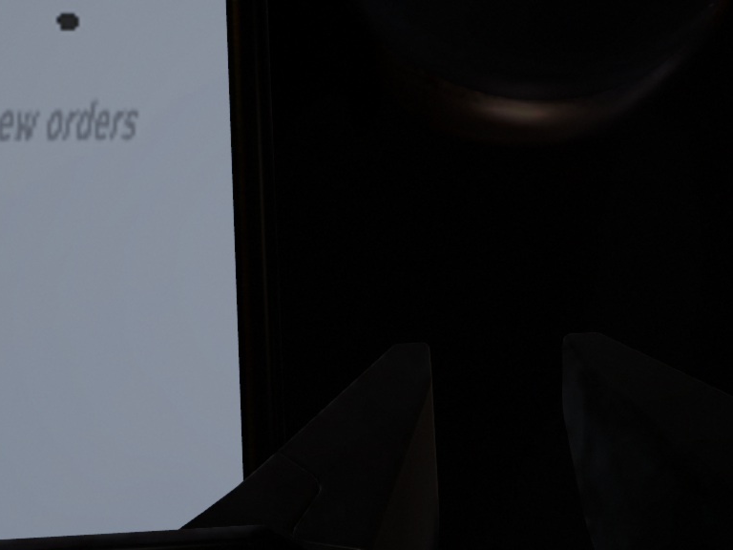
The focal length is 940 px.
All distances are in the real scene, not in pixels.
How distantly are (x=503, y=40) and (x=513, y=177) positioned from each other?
0.031 meters

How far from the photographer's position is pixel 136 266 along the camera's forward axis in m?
0.164

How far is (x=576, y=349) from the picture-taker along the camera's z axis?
0.100 meters

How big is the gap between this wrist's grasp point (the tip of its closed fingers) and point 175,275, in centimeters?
7.3

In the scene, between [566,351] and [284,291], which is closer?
[566,351]

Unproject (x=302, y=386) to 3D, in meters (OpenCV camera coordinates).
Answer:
(-0.013, 0.022, 0.188)

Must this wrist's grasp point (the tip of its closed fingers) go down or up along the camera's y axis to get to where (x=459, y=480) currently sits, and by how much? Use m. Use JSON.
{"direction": "down", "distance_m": 0.028}

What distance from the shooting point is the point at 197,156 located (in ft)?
0.550

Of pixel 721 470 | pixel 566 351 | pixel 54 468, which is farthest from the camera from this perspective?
pixel 54 468

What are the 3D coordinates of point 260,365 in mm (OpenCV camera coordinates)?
(-18, 16, 165)

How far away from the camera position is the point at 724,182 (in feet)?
0.682

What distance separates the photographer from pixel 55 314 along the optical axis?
0.162m

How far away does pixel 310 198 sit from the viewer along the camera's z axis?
0.199 metres

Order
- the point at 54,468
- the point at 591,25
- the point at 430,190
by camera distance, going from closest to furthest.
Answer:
the point at 54,468
the point at 591,25
the point at 430,190

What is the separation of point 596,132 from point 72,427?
126mm

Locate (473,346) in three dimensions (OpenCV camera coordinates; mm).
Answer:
(22, 15, 193)

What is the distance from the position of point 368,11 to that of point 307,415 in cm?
8.7

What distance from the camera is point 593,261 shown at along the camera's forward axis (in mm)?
200

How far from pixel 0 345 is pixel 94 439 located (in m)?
0.022

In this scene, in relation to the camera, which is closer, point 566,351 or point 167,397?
point 566,351

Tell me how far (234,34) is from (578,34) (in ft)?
0.219

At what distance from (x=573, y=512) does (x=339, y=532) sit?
0.439ft

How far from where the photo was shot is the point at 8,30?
16.7 cm

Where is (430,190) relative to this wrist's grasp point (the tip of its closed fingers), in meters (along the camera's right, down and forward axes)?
(-0.002, -0.031, 0.090)

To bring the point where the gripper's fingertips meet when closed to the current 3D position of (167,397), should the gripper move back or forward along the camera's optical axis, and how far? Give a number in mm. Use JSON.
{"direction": "forward", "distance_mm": 51}

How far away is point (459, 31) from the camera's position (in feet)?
0.622

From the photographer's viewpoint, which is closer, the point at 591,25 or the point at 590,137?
the point at 591,25
